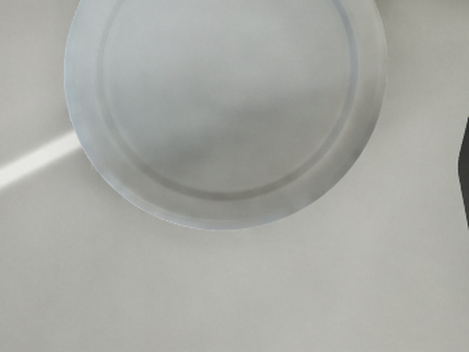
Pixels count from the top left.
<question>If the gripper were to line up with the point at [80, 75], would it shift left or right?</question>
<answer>Left, that's it.</answer>
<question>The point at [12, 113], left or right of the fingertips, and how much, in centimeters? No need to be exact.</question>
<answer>My estimate is 3 cm left.</answer>
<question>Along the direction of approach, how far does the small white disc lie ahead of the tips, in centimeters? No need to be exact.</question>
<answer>About 1 cm, forward only.</answer>
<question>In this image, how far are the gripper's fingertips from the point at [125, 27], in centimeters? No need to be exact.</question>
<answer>roughly 2 cm</answer>
